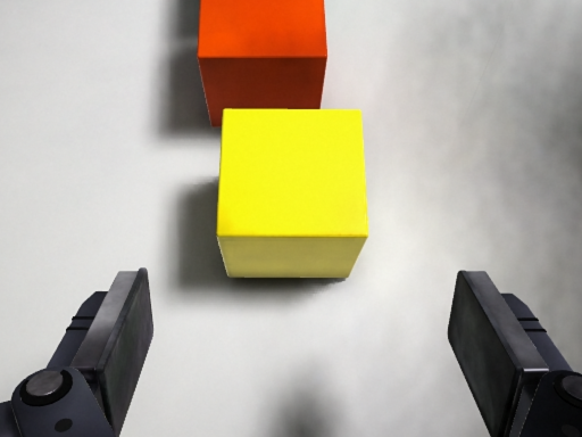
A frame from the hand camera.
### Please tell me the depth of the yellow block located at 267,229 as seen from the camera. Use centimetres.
Close to 17.1 centimetres.

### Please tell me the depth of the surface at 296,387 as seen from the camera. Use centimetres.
Close to 20.0 centimetres.

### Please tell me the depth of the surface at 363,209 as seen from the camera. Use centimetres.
Close to 17.5 centimetres.

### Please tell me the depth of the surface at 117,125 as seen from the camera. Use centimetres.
Close to 24.1 centimetres.

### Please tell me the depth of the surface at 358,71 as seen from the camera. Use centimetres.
Close to 25.7 centimetres.

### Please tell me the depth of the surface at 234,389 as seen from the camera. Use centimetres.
Close to 19.9 centimetres.

